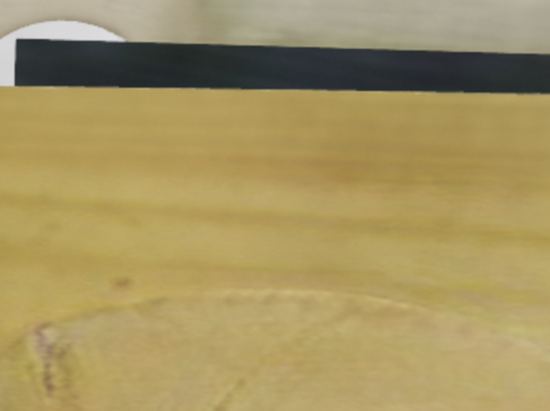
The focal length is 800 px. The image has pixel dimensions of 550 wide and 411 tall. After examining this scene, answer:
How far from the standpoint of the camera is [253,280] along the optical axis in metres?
0.28

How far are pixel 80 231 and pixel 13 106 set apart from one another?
2.04 inches

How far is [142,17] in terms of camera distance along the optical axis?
121.4cm

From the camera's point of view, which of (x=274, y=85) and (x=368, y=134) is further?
(x=274, y=85)

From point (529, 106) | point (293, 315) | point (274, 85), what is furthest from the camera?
point (274, 85)

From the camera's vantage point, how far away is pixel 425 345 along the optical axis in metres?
0.27

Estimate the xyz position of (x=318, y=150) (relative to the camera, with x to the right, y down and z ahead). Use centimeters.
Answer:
(1.4, -1.9, 27.1)

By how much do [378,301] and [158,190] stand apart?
0.08m

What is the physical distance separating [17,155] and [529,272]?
0.18 m

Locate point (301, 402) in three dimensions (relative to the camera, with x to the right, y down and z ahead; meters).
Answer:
(0.009, 0.067, 0.283)

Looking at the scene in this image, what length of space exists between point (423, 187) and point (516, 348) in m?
0.06

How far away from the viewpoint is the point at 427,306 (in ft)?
0.89

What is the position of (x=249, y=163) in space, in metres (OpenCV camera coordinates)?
(-0.009, -0.015, 0.275)

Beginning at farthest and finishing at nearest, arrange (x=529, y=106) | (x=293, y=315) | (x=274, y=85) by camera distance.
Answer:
(x=274, y=85) → (x=293, y=315) → (x=529, y=106)

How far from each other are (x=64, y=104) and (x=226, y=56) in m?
0.53

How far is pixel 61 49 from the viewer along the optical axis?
0.82 m

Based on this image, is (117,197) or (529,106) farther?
(117,197)

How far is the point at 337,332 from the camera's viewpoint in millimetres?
278

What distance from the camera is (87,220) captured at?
286 mm

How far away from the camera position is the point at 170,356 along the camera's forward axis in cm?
28.8

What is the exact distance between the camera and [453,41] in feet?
3.79

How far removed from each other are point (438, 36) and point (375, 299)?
37.21 inches
